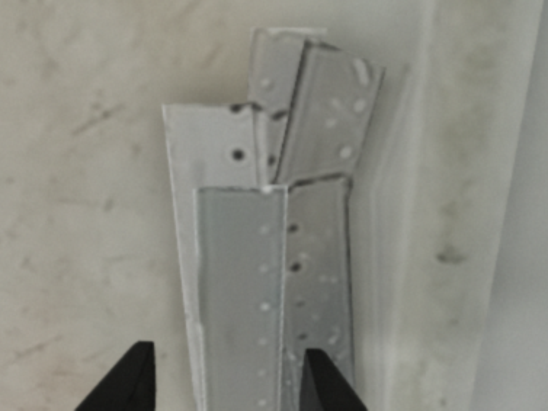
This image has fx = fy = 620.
The range from the camera to the grey metal strip at pixel (x=239, y=215) is 98 mm.
The range from the camera to pixel (x=454, y=7) is 87 mm.
The side-to-side move that centers the gripper on pixel (x=454, y=7) is 32 mm to the right.
To aim the arm at the grey metal strip at pixel (x=239, y=215), jog it 2 mm to the right and 29 mm up.
